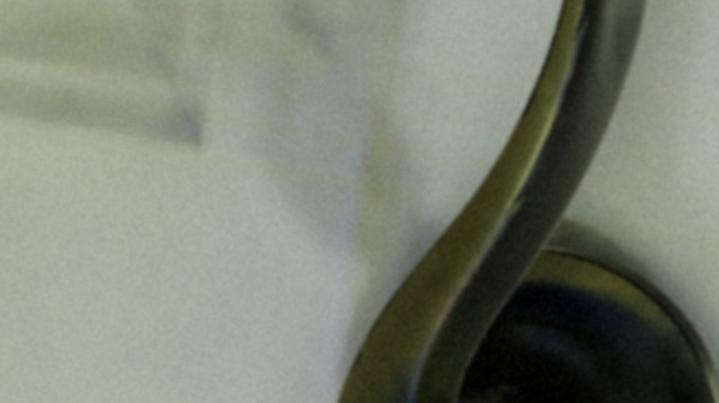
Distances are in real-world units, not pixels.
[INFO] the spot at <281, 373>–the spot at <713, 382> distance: 3.1 inches
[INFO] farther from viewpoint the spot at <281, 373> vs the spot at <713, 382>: the spot at <281, 373>
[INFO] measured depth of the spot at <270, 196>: 9.1 inches
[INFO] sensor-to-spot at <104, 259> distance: 9.7 inches
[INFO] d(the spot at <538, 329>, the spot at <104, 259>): 3.6 inches
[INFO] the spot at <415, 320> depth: 6.2 inches
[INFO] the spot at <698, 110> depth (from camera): 7.8 inches
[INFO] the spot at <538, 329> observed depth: 7.8 inches
